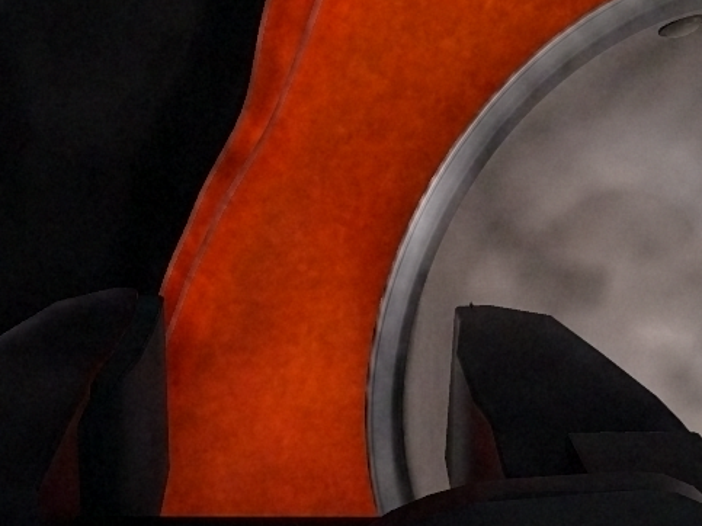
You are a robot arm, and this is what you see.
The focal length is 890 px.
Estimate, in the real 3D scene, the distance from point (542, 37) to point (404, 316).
That's roughly 5 cm.
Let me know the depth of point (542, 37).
12 cm from the camera.
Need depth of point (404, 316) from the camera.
I'd say 9 cm.
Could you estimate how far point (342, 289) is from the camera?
Somewhere near 12 cm.
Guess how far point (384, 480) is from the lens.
Around 10 cm.
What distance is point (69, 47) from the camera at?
I'd estimate 12 cm.
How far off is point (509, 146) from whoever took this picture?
Roughly 12 cm from the viewpoint.
